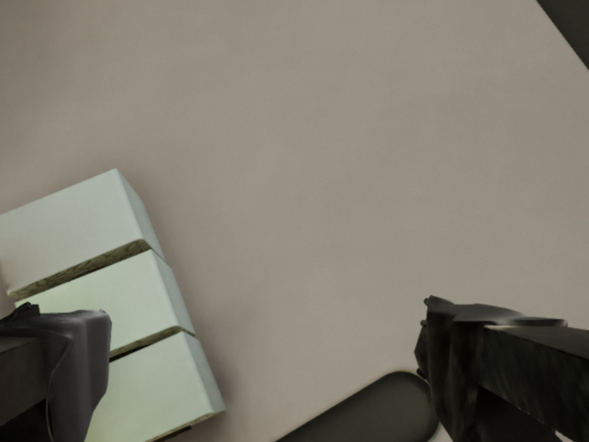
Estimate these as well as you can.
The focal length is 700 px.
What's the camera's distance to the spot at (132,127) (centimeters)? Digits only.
22.1
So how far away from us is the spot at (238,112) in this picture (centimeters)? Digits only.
22.2
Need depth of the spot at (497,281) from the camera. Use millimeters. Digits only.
210
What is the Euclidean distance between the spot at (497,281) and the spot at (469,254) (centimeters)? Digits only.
1.1
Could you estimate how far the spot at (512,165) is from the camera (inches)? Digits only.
8.6
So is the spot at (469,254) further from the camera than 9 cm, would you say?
Yep
